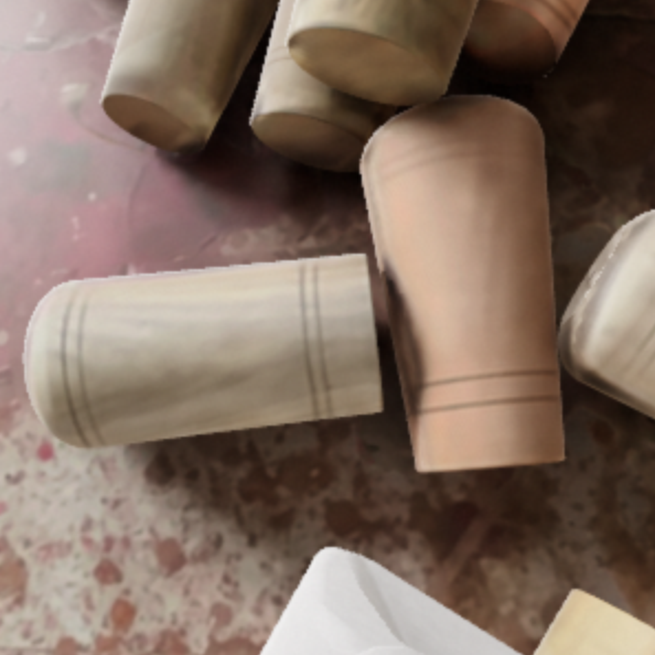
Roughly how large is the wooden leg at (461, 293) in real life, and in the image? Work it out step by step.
Real size ≈ 12.5 cm
Opposite edges: (448, 97), (473, 469)
Size in pixels = sqrt((473 - 448)^2 + (469 - 97)^2) = 373 px
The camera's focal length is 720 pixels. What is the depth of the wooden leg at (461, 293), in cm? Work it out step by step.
Depth = focal length * real size / size in pixels = 720 * 12.5 / 373 = 24.1 cm
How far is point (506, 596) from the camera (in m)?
0.268
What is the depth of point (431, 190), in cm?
24.4
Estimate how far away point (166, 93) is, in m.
0.292
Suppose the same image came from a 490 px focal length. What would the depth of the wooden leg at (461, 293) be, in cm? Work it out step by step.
Depth = focal length * real size / size in pixels = 490 * 12.5 / 373 = 16.4 cm
